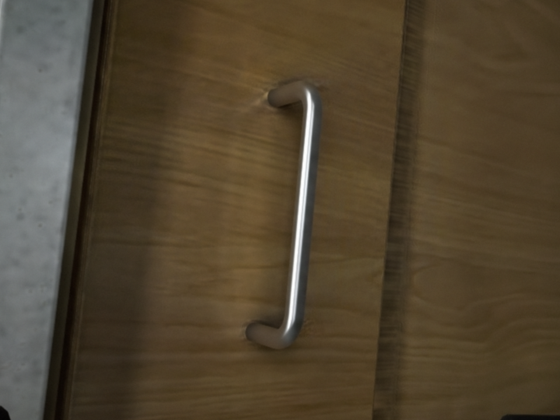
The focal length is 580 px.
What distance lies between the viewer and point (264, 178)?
0.252 metres

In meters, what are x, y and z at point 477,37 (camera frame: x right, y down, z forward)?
(0.115, -0.101, 0.342)

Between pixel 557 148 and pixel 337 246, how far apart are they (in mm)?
203

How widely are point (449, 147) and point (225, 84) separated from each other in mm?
147

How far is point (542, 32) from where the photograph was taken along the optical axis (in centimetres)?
37.9

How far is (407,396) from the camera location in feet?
1.011

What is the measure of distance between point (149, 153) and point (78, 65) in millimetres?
41

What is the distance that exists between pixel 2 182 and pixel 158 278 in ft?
0.219

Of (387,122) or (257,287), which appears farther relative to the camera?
(387,122)

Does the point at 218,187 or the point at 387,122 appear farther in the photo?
the point at 387,122

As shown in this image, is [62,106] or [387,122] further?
[387,122]

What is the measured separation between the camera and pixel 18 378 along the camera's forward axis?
0.188m

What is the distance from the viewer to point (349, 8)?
0.280 meters

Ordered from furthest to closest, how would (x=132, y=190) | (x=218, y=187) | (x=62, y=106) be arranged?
(x=218, y=187) → (x=132, y=190) → (x=62, y=106)

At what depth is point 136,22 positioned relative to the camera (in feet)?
0.723

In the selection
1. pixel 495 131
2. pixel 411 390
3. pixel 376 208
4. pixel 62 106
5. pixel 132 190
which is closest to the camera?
pixel 62 106

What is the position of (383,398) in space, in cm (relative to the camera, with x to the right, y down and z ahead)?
(5.3, 9.7, 29.8)

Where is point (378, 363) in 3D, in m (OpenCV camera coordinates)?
(0.050, 0.078, 0.297)

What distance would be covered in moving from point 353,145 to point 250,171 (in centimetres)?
6.0

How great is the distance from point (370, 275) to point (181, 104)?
12.5 centimetres

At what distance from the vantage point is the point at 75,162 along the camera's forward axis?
205 millimetres

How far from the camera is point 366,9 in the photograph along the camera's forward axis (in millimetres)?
287

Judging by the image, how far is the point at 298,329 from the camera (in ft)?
0.732
